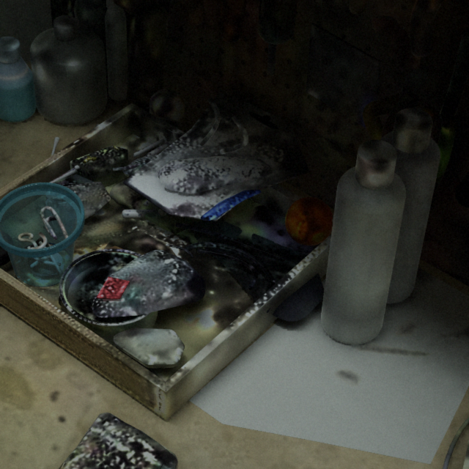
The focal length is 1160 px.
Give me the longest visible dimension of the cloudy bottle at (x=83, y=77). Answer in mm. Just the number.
105
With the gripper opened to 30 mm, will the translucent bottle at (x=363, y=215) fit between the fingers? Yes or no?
no
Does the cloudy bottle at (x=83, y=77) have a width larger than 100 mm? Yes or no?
no
